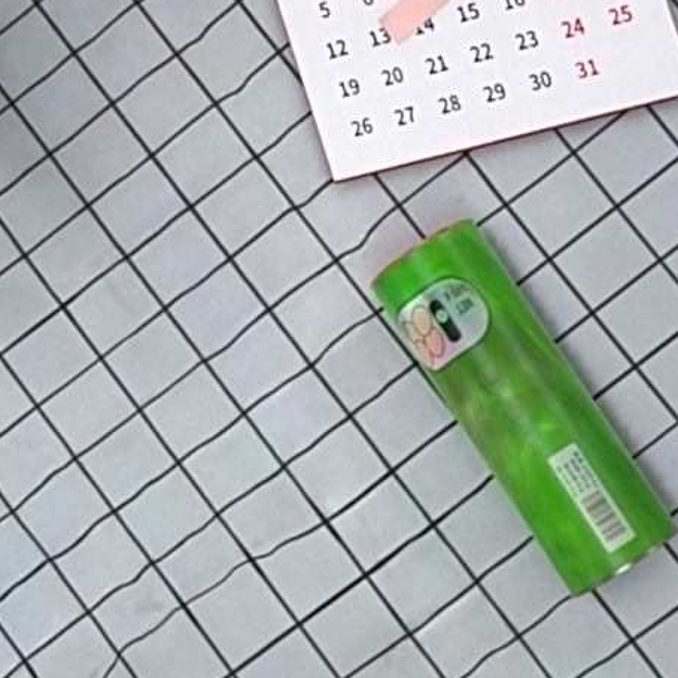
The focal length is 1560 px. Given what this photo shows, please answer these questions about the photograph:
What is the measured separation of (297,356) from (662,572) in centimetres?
23.0

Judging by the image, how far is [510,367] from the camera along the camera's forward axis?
0.78 m

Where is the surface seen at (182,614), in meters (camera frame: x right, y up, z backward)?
(-0.087, -0.153, -0.866)

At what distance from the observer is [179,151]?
2.903 ft

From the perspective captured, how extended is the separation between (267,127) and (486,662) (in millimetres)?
320

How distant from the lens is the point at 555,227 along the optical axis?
85.1 centimetres

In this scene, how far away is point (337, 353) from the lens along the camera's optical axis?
2.833 feet

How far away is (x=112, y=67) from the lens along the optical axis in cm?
89.4

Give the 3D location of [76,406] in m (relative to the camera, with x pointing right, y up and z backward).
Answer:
(-0.149, -0.038, -0.883)

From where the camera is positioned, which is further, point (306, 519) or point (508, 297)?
point (306, 519)

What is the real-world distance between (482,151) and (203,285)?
0.17m

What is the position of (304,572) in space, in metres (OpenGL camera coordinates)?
(-0.019, -0.129, -0.858)

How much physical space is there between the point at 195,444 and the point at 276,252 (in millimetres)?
117

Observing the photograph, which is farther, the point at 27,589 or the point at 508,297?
the point at 27,589

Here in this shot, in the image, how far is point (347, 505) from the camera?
85.7cm

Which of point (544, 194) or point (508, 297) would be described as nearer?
point (508, 297)

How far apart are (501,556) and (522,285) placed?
148 mm

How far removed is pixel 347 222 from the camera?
86.8cm

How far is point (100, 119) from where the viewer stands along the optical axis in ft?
2.93

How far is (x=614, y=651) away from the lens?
2.726 feet

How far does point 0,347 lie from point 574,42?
36.5cm
